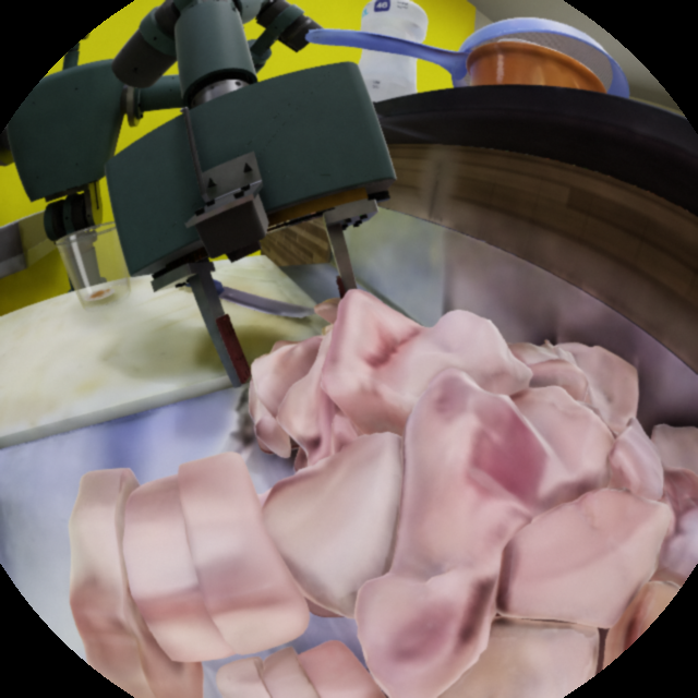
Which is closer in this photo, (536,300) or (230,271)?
(536,300)

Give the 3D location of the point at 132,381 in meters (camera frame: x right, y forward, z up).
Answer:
(-0.144, 0.149, -0.021)

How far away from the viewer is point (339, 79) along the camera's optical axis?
9.3 cm

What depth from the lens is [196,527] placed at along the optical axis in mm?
50

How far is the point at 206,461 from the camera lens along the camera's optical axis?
2.64 inches

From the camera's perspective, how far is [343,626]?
0.072 meters

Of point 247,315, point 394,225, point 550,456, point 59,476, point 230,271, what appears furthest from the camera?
point 230,271

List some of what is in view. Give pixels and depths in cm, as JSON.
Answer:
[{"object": "raw meat slice", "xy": [94, 540], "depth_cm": 3.4}, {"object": "clear tumbler", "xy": [108, 286], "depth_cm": 20.7}]

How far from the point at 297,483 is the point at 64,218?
83.3 cm

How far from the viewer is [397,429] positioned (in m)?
0.091

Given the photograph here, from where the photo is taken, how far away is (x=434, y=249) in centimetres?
24.1

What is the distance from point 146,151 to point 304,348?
0.138 m

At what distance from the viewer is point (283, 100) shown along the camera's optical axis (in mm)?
96

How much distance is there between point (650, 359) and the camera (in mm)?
96

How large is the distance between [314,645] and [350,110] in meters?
0.229

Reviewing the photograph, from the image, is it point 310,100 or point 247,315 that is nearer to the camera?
point 310,100

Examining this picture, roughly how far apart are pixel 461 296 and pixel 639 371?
0.510 ft

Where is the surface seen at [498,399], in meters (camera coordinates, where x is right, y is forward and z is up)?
(0.041, 0.069, -0.014)
